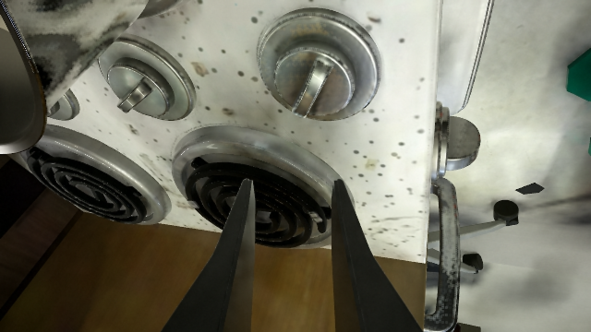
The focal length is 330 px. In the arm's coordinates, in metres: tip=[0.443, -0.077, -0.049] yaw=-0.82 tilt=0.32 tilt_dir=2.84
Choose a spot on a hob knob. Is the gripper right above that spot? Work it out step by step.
Hob knob: at (320, 82)
Where the gripper would land: (324, 100)
Error right in the picture ≈ -0.001 m
Error up in the picture ≈ 0.015 m
Picture right, in the arm's axes = (cos(yaw), sin(yaw)) = (cos(-0.82), sin(-0.82)) = (0.682, -0.731)
Picture up, in the arm's axes = (-sin(yaw), cos(yaw)) = (0.731, 0.682)
Move = error right × picture right + error up × picture up = -0.001 × (0.682, -0.731) + 0.015 × (0.731, 0.682) = (0.010, 0.011) m
Target = tip + move = (0.443, -0.077) + (0.010, 0.011) = (0.453, -0.066) m
Length of the move = √(0.010² + 0.011²) = 0.015 m
Lined up (within 0.02 m)? 0.015 < 0.02, so yes
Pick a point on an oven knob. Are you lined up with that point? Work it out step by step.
Oven knob: at (454, 141)
Where the gripper would land: (324, 100)
Error right in the picture ≈ 0.078 m
Error up in the picture ≈ -0.067 m
Picture right, in the arm's axes = (cos(yaw), sin(yaw)) = (cos(-0.82), sin(-0.82)) = (0.682, -0.731)
Picture up, in the arm's axes = (-sin(yaw), cos(yaw)) = (0.731, 0.682)
Move = error right × picture right + error up × picture up = 0.078 × (0.682, -0.731) + (-0.067) × (0.731, 0.682) = (0.004, -0.103) m
Target = tip + move = (0.443, -0.077) + (0.004, -0.103) = (0.447, -0.180) m
Length of the move = √(0.004² + (-0.103)²) = 0.103 m
Lined up (within 0.02 m)? 0.103 ≥ 0.02, so no
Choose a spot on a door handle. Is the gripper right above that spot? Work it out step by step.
Door handle: at (444, 302)
Where the gripper would land: (324, 100)
Error right in the picture ≈ 0.116 m
Error up in the picture ≈ -0.192 m
Picture right, in the arm's axes = (cos(yaw), sin(yaw)) = (cos(-0.82), sin(-0.82)) = (0.682, -0.731)
Picture up, in the arm's axes = (-sin(yaw), cos(yaw)) = (0.731, 0.682)
Move = error right × picture right + error up × picture up = 0.116 × (0.682, -0.731) + (-0.192) × (0.731, 0.682) = (-0.061, -0.216) m
Target = tip + move = (0.443, -0.077) + (-0.061, -0.216) = (0.382, -0.293) m
Length of the move = √((-0.061)² + (-0.216)²) = 0.224 m
Lined up (within 0.02 m)? 0.224 ≥ 0.02, so no
